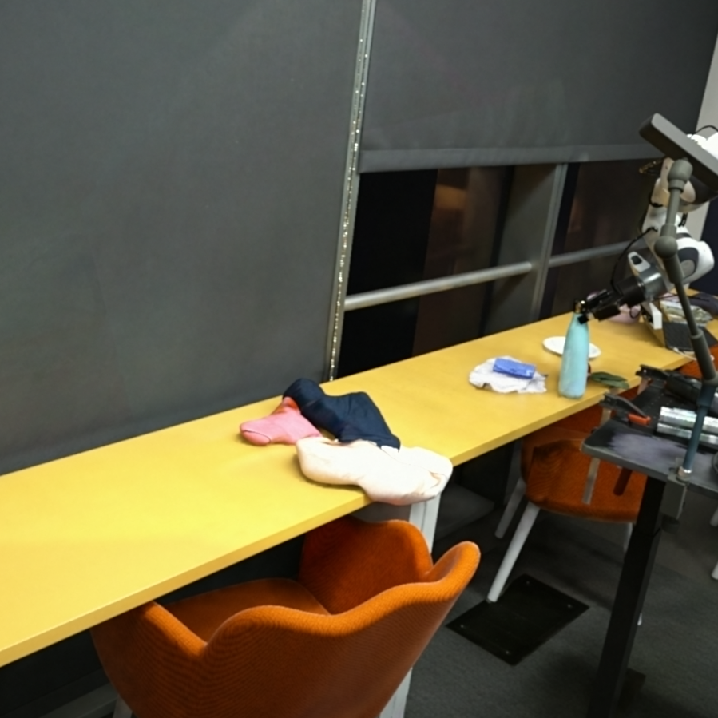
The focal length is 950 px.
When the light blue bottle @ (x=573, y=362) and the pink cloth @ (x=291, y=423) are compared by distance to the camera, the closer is the pink cloth.
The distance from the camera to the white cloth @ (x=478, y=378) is 2.52 metres.
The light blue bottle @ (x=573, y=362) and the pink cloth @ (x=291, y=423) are 0.81 metres apart.
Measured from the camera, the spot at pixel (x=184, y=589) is 2.32 metres away.
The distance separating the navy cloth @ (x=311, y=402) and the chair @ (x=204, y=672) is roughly 0.76 metres.
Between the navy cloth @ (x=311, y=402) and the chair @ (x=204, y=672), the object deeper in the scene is the navy cloth.
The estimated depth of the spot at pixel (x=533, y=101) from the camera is 2.79 metres.
